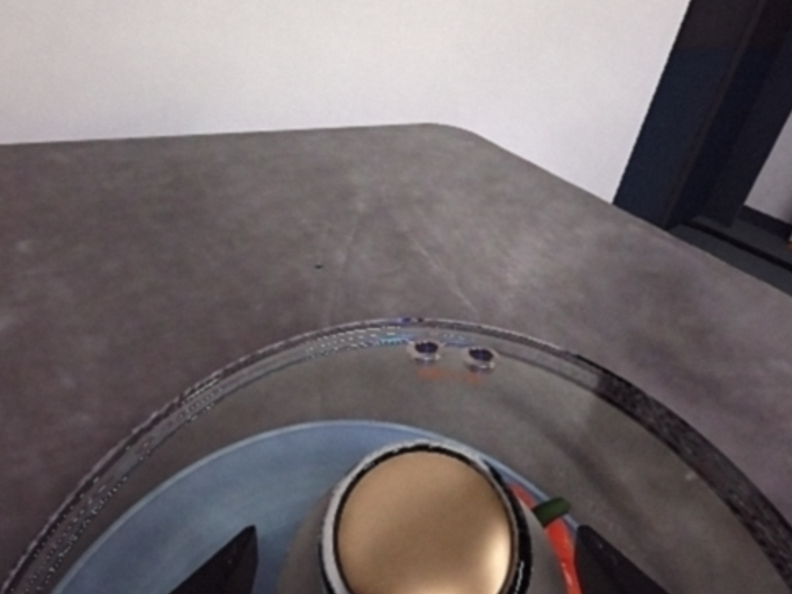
Relative to the hand, does the spot at (x=746, y=307) fall on the left or right?
right
What is the full left/right, up/down, forward/back move of the jaws toward the spot at (x=140, y=222), in centimetres? Use signs: + is right and up and forward.
[-20.2, 3.8, 28.4]
How far ahead of the fingertips, in the direction they point, is the spot at (x=746, y=307), in centimetres?
31.1
